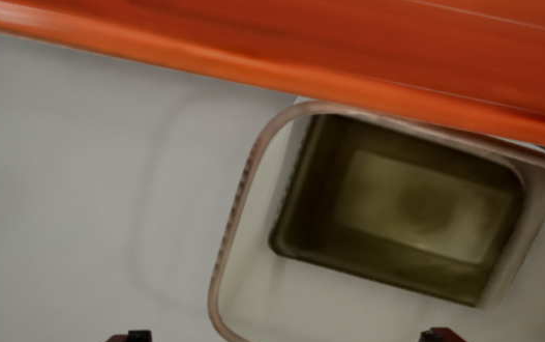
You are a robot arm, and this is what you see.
Is the surface at (494,16) or is the surface at (55,32) the farther one from the camera? The surface at (494,16)
In this picture, how far from the camera is the surface at (124,277) in inches? 9.8 inches
What's the camera's distance to the surface at (390,182) in inches? 8.8 inches
Depth to the surface at (233,211), please. Answer in inches. 7.4 inches
What distance separates the surface at (498,267) from the surface at (124,277) in inches? 5.1 inches
